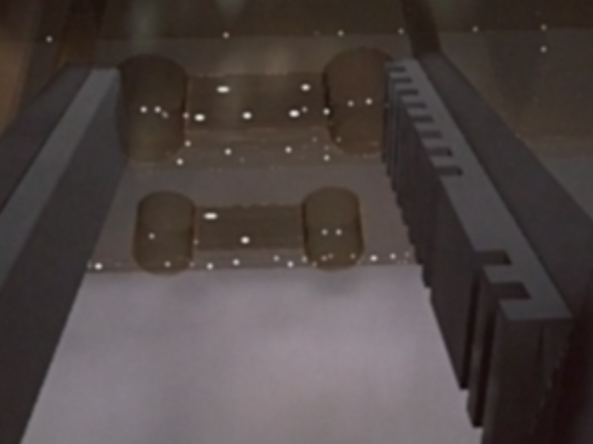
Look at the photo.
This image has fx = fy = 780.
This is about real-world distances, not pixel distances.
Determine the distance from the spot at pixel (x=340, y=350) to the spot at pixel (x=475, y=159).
7 centimeters.
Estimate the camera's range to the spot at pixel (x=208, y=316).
13 centimeters.
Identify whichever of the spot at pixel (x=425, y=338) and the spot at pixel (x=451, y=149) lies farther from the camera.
The spot at pixel (x=425, y=338).
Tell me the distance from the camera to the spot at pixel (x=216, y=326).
13 centimeters.
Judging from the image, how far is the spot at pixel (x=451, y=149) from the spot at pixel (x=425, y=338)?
7 centimeters.
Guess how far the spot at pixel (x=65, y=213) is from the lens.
7 centimeters.
